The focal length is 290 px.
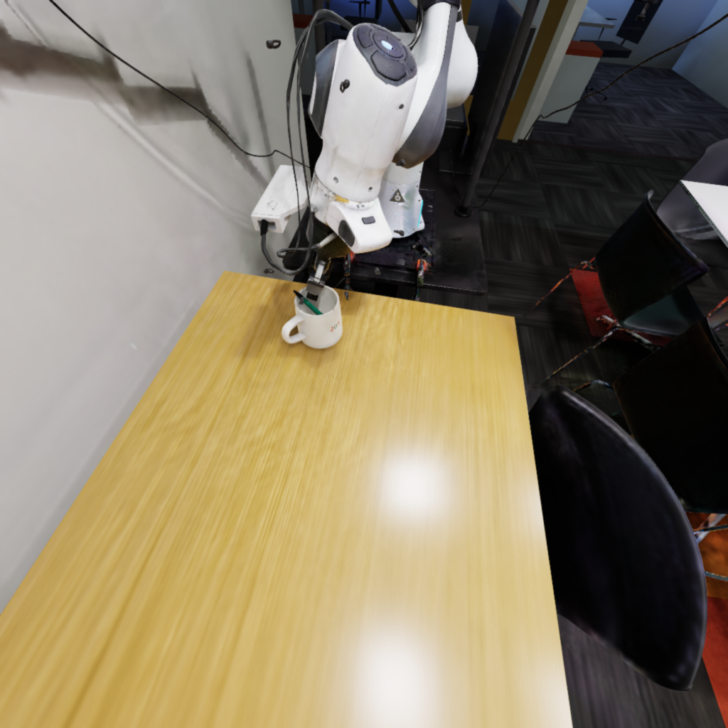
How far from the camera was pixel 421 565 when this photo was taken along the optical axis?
43.9 cm

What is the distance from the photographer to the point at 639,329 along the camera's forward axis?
1143mm

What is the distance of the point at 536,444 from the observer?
74.3 centimetres

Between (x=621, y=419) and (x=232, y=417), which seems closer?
(x=232, y=417)

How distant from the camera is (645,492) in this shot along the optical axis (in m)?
0.512

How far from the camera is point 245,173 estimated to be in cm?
105.5

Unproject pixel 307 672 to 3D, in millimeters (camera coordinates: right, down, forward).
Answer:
(-73, 399, 372)

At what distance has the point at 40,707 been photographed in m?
0.345

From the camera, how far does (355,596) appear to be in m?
0.415

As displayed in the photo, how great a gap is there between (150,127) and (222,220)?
31.4 centimetres

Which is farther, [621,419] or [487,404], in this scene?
[621,419]

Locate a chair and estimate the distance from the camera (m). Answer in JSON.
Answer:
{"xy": [660, 281], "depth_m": 0.985}

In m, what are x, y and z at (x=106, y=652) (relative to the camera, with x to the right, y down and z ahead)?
(-0.333, 0.373, 0.372)

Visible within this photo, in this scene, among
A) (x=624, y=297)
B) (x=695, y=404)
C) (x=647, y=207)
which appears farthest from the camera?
(x=624, y=297)

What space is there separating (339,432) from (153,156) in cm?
76.6

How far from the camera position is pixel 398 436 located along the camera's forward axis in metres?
0.543

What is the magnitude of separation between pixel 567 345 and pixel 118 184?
80.01 inches

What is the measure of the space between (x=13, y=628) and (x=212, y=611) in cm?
25.4
